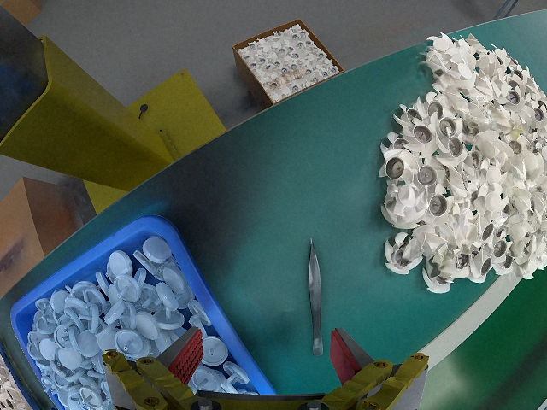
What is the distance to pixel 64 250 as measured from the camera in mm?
270

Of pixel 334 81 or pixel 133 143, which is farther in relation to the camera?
pixel 133 143

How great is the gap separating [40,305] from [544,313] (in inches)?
31.39

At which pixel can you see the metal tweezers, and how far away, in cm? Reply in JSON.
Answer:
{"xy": [316, 298], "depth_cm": 26.3}

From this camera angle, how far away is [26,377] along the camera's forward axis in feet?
0.808

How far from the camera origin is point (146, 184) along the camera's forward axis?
0.913 ft

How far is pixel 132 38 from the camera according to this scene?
1.097 m

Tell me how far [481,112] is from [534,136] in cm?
16.3

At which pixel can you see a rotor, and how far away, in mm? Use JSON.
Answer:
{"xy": [408, 196], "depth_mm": 234}

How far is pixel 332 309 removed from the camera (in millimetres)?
267

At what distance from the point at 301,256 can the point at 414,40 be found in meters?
1.465

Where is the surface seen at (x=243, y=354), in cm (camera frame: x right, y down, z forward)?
(-3.0, 14.6, 23.1)

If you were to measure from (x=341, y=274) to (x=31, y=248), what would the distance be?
104.6 centimetres

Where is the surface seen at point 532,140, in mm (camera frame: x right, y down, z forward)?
(398, -99, 260)

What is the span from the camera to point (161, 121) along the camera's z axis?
29.78 inches

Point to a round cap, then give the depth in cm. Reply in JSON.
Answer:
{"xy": [132, 286], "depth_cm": 23.3}

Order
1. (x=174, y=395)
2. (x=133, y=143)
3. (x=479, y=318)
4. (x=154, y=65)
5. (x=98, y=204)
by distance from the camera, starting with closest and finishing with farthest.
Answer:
(x=174, y=395)
(x=479, y=318)
(x=133, y=143)
(x=98, y=204)
(x=154, y=65)

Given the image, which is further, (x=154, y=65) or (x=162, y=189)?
(x=154, y=65)

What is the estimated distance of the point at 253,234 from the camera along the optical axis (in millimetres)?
274

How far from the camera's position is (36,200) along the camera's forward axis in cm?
74.4
